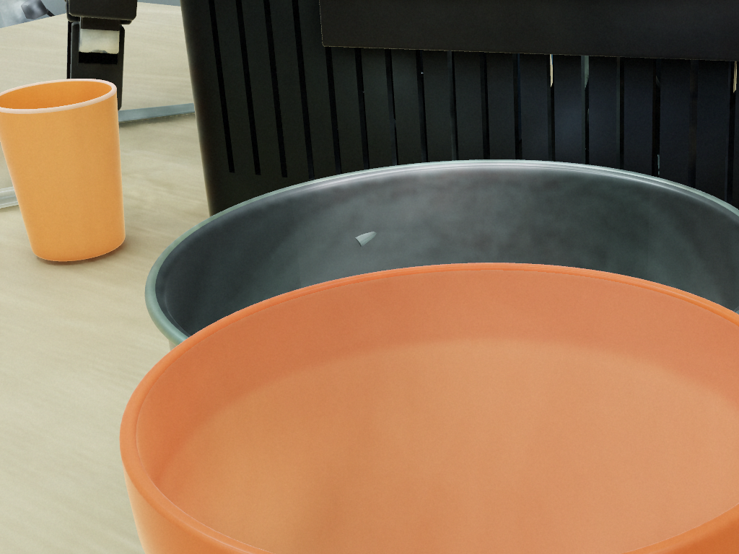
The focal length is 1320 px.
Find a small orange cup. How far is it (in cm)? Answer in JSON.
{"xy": [47, 179], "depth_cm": 41.7}
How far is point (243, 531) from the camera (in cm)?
17.1
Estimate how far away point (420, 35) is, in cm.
37.0
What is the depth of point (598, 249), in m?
0.31
